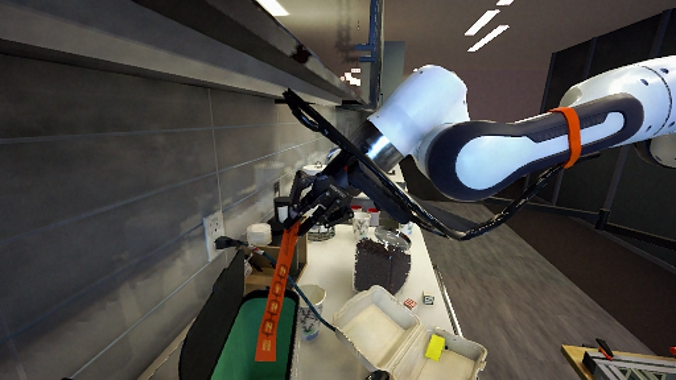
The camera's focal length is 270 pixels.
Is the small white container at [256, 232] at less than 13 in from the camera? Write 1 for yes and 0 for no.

0

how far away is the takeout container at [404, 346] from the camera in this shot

The z-distance from the camera to the takeout container at [404, 346] is 23.7 in.

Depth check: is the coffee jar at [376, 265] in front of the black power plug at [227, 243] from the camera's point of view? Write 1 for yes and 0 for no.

0

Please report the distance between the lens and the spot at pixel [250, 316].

As far as I can tell, the spot at pixel [250, 316] is 20.7 in from the camera.

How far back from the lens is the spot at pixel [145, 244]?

The spot at pixel [145, 244] is at a depth of 18.1 in.

